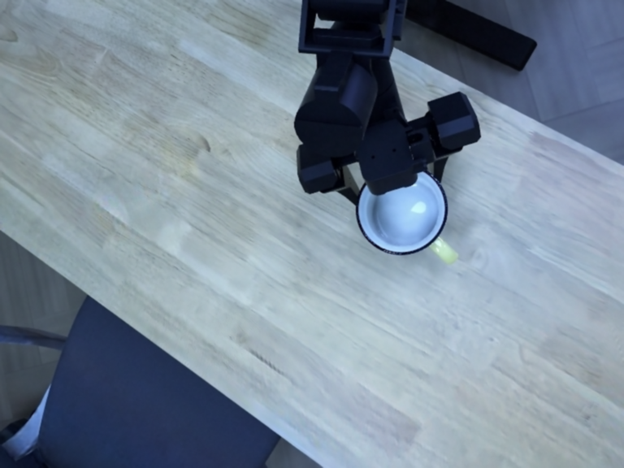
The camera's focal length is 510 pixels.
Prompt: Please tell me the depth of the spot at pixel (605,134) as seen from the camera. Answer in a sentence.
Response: The camera depth at the spot at pixel (605,134) is 122.8 cm.

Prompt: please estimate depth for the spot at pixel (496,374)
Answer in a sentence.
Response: The z-distance from the camera to the spot at pixel (496,374) is 61.8 cm.

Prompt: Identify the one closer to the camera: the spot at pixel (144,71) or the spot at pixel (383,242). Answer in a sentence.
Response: From the camera's viewpoint, the closer of the spot at pixel (144,71) and the spot at pixel (383,242) is the spot at pixel (383,242).

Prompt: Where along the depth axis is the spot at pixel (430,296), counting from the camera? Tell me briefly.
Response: The spot at pixel (430,296) sits 63.8 cm from the camera.

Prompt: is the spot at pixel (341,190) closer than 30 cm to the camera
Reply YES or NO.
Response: NO

